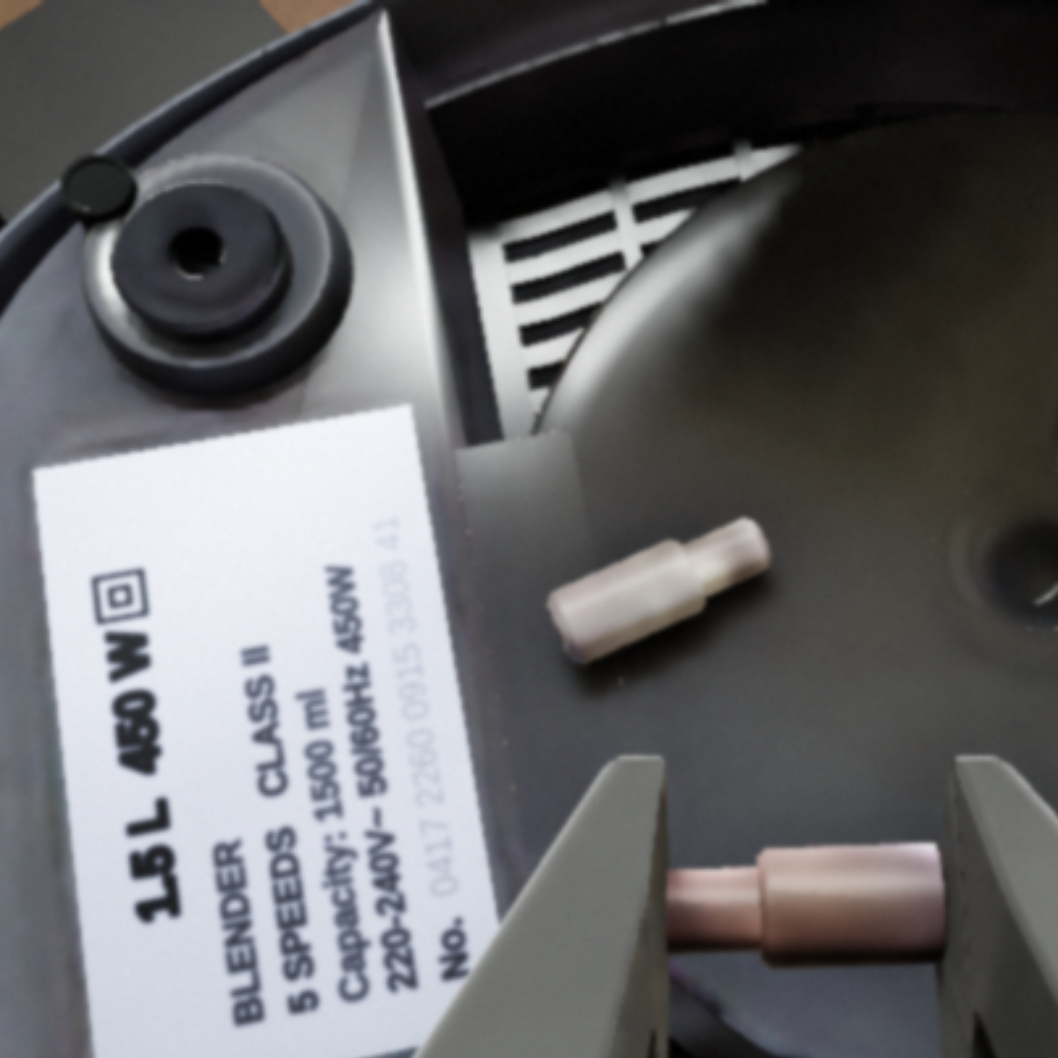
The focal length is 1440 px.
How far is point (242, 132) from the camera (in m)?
0.140
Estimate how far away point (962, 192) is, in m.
0.139
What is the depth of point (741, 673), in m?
0.127
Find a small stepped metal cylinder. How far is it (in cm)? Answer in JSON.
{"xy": [859, 920], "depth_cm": 8.5}
